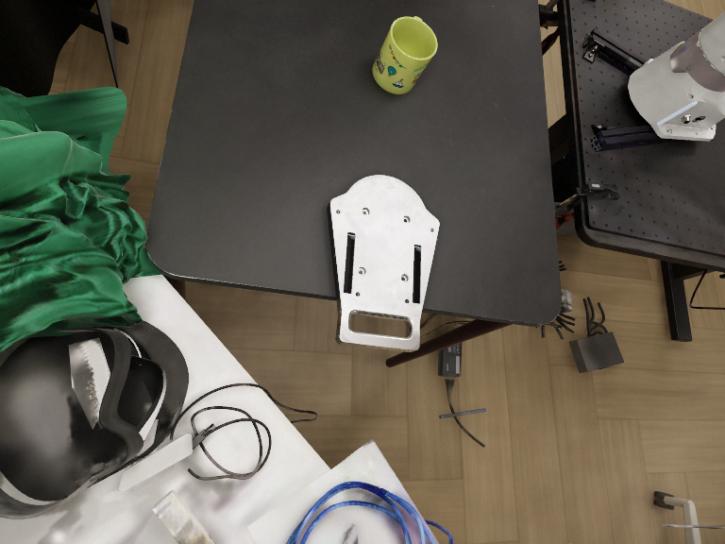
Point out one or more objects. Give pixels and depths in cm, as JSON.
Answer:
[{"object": "yellow green cup", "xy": [416, 45], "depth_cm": 85.5}, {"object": "silver metal plate", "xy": [385, 289], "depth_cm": 73.5}]

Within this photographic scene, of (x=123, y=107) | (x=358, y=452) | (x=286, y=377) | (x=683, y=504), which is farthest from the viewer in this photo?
(x=683, y=504)

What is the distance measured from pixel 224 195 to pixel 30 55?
997 millimetres

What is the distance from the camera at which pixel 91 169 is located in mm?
642

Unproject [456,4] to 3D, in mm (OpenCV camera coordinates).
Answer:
(193, -551, 989)

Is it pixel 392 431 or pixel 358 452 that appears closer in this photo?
pixel 358 452

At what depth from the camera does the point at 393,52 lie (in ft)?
2.600

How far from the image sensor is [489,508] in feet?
4.919

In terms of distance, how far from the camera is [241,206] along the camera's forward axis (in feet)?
2.367

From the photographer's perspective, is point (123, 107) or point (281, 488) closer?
point (281, 488)

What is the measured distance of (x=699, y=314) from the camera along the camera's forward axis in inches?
79.64

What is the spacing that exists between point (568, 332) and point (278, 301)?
1.079 meters

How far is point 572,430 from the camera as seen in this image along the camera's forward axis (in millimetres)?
1672

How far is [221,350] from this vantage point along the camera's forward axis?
67.7 cm

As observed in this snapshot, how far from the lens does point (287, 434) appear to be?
673mm

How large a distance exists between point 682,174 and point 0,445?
4.142 ft

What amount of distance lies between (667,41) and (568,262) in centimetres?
90.6

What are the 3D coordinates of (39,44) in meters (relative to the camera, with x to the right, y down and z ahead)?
(-0.892, -0.627, 1.326)
